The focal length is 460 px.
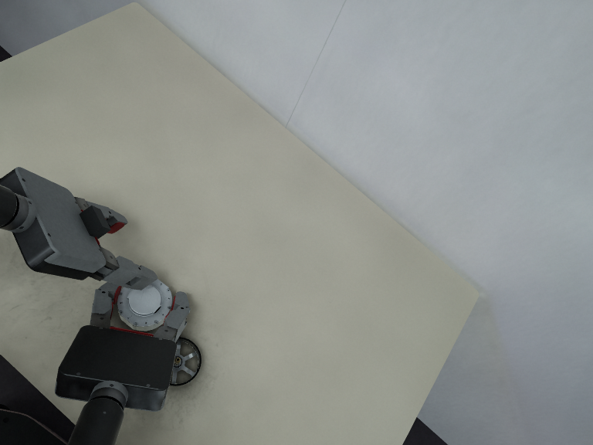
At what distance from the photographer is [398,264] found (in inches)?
43.45

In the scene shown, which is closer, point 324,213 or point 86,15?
point 324,213

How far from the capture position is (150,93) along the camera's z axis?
1103 mm

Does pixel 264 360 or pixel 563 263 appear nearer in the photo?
pixel 264 360

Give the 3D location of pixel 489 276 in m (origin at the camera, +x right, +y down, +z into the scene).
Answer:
(0.461, 0.130, 1.106)

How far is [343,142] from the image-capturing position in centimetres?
111.8

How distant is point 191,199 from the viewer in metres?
1.007

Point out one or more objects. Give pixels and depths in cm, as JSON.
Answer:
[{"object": "silver spoked rotor", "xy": [174, 375], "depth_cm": 82.8}]

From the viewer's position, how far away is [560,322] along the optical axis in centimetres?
106.2

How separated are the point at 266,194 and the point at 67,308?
476 millimetres

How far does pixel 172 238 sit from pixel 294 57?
0.486m

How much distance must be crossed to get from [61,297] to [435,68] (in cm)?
80.3

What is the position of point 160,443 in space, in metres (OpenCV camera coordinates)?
(-0.230, 0.371, 0.778)

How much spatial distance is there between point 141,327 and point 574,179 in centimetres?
82.3

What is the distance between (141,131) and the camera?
1.046 meters

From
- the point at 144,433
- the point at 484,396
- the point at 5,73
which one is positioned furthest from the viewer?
the point at 484,396

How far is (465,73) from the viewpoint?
32.78 inches

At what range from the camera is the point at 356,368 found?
0.950 metres
